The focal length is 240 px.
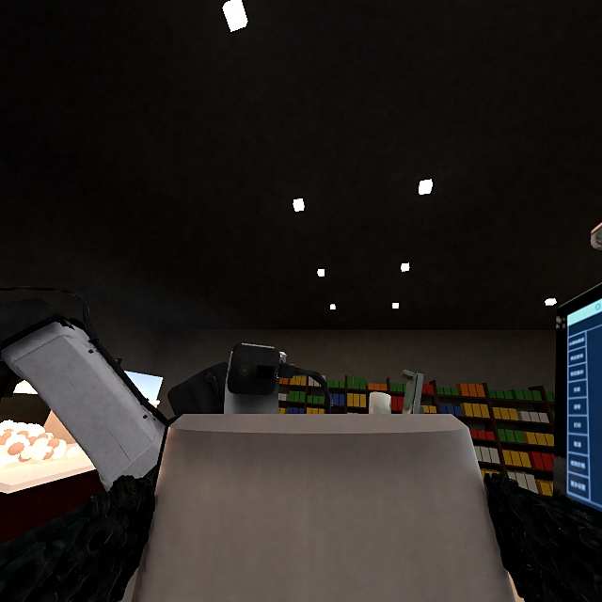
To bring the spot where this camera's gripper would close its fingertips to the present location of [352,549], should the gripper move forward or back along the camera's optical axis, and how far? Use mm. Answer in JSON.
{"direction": "back", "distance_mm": 21}

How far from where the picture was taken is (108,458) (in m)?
0.22

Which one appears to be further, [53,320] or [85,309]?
[85,309]

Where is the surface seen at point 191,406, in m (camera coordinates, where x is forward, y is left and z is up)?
(0.260, 0.121, -0.117)

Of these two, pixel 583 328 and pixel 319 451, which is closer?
pixel 319 451

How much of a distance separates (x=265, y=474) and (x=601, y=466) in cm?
38.4

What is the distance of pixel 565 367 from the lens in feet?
1.04

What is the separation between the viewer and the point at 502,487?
5.9 cm

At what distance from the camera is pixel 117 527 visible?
0.173 feet

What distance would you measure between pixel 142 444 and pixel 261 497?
0.817 feet

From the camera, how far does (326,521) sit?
4.6 centimetres

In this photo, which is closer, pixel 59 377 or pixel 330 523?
pixel 330 523

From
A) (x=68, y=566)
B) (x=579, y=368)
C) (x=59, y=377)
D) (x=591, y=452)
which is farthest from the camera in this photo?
(x=579, y=368)

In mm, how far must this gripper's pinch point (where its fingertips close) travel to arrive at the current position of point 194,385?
236

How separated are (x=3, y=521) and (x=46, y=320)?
66.39 inches

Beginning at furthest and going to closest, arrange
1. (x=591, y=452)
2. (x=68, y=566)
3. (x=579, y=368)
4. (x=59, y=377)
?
(x=579, y=368) → (x=591, y=452) → (x=59, y=377) → (x=68, y=566)

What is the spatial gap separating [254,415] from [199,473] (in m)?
0.02

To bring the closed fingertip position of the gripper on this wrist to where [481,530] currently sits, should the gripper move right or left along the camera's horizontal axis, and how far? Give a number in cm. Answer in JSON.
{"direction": "right", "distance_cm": 3.8}

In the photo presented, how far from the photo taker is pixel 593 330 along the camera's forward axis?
11.37 inches

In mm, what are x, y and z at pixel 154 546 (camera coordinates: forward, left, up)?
(58, 36, -61)

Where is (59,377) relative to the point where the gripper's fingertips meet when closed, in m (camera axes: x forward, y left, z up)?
(0.165, 0.242, -0.020)

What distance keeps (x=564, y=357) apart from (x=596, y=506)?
16.9 cm

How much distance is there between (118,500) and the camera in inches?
2.12

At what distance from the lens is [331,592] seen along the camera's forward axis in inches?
1.66

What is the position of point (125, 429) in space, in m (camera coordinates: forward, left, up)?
(0.231, 0.172, -0.126)

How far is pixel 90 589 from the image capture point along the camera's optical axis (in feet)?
0.16

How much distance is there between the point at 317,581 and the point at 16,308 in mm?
336
